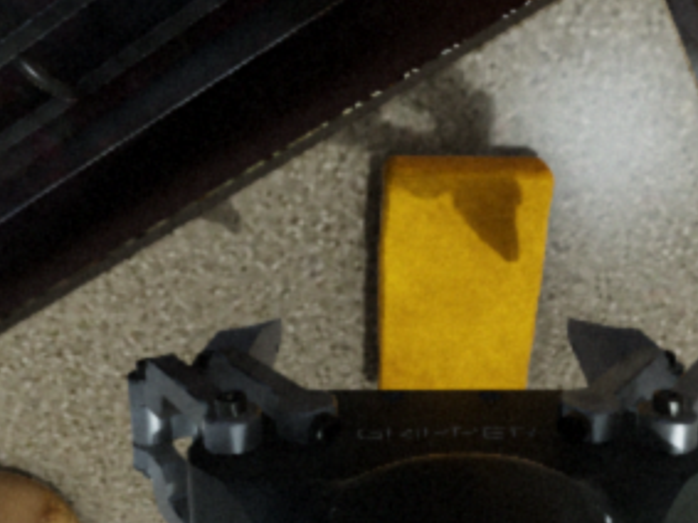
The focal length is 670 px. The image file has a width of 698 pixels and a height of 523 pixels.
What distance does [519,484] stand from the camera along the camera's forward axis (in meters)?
0.09

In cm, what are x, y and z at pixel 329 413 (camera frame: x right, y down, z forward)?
(-0.3, 2.7, 12.0)

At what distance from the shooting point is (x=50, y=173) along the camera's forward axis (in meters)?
0.28

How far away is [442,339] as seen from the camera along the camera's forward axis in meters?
0.27

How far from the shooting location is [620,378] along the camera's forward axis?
0.13 metres

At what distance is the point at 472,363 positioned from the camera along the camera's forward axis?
27.2 centimetres

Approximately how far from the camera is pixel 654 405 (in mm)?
115

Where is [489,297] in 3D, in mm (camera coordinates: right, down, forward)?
(55, 14, 258)

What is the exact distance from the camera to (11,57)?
9.14 inches

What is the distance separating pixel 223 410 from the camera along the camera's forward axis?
0.389 feet
